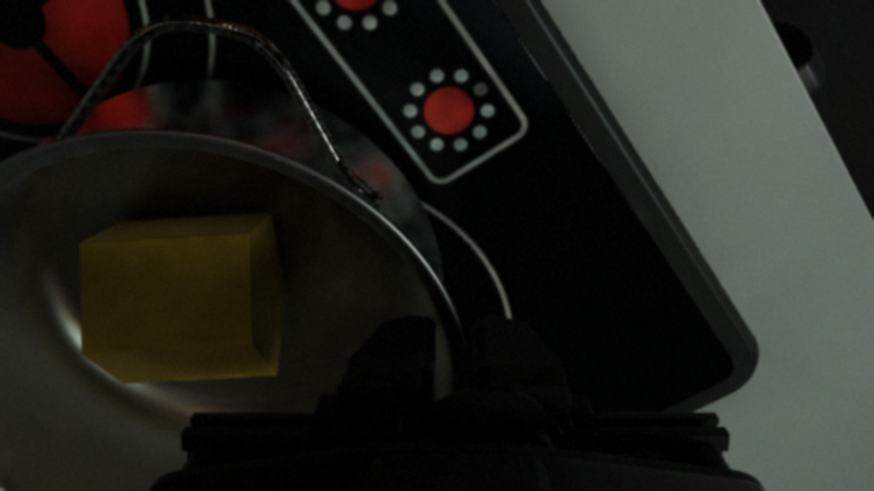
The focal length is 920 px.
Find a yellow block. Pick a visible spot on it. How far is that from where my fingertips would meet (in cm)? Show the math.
Where the fingertips would meet: pixel (453, 357), depth ≈ 21.1 cm
Yellow block: pixel (150, 278), depth ≈ 20.5 cm
Ahead = object depth − fingertip depth = 20.5 − 21.1 = -0.6 cm
Right of the fingertips ≈ -6.8 cm
Down from the fingertips ≈ -1.8 cm
Distance = √(ahead² + right² + down²) = √((-0.6)² + (-6.8)² + (-1.8)²) = 7.1 cm
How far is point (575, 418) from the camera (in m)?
0.168
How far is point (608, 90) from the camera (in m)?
0.222
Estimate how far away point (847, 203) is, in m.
0.237
